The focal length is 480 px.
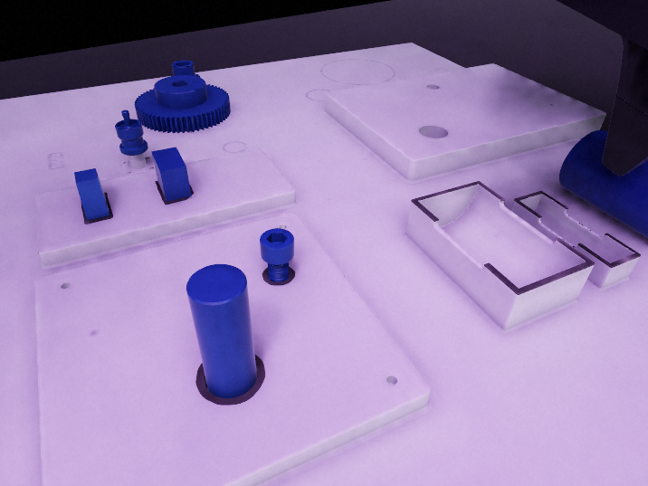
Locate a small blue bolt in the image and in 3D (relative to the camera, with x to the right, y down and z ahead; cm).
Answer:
(280, 239), at (-1.7, -0.1, 18.2)

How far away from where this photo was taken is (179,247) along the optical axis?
7.93 inches

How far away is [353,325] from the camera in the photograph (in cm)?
17.0

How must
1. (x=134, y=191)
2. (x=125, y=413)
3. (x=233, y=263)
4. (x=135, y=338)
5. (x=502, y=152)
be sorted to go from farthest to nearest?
(x=502, y=152) → (x=134, y=191) → (x=233, y=263) → (x=135, y=338) → (x=125, y=413)

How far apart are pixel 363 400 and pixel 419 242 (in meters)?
0.090

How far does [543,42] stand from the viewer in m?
0.499

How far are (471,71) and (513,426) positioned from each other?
289 millimetres

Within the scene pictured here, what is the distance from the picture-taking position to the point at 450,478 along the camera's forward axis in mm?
137

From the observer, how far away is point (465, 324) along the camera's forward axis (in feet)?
0.599

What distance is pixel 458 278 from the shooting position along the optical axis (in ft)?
0.644

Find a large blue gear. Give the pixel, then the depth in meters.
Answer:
(175, 108), 0.308 meters

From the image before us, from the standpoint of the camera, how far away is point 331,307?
0.176m

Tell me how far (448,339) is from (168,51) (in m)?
0.401

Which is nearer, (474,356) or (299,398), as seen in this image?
(299,398)

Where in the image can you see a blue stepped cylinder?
(133, 140)

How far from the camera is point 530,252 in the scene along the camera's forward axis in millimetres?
203

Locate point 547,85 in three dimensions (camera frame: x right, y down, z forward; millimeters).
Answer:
(187, -131, 401)

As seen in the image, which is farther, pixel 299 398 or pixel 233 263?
pixel 233 263

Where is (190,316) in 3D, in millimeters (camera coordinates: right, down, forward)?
(-48, 26, 171)

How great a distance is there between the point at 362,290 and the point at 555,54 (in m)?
0.397

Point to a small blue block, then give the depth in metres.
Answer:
(85, 177), 0.211 metres
